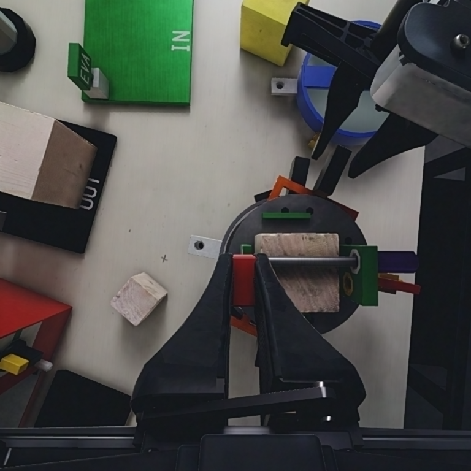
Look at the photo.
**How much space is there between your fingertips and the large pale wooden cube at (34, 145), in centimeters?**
approx 24.0 cm

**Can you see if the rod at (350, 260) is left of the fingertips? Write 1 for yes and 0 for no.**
0

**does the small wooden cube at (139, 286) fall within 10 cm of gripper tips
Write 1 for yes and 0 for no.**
0

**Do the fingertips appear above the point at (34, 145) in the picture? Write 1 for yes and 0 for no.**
0.

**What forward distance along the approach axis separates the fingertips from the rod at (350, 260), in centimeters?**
The rod at (350, 260) is 1.6 cm ahead.

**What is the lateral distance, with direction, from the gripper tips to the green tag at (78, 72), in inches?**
6.5 in left, roughly.

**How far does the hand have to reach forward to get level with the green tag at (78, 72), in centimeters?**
Approx. 22.0 cm.

